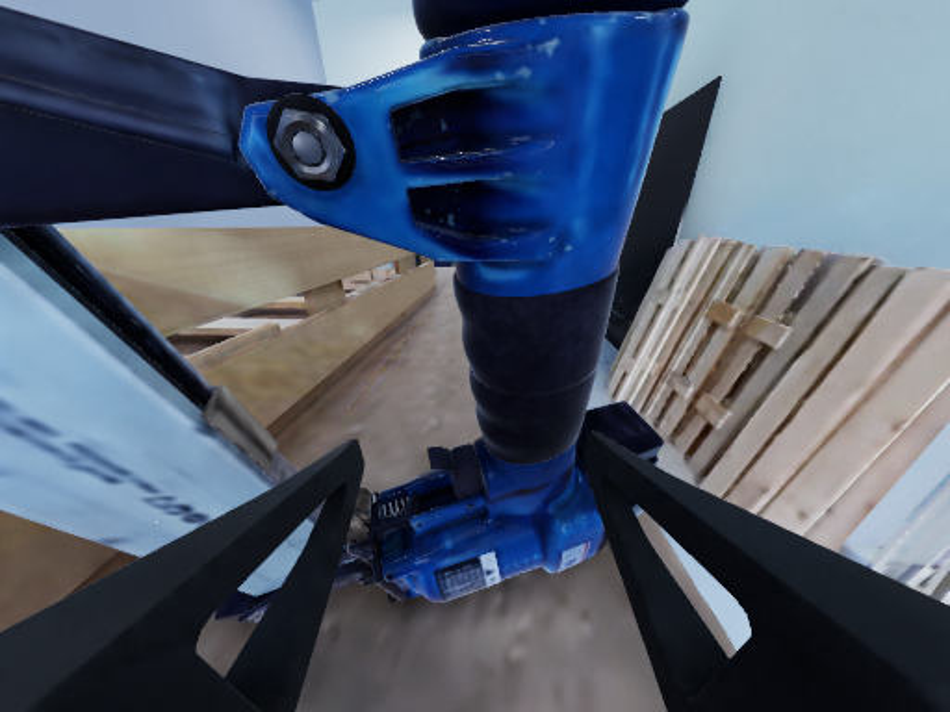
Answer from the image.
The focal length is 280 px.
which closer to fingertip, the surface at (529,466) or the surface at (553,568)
the surface at (529,466)

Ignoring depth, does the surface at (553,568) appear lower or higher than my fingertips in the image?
lower

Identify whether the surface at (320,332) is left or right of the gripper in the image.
left

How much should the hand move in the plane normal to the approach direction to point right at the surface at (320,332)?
0.215m to the left, 0.066m down

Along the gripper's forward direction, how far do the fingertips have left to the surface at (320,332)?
approximately 0.291m

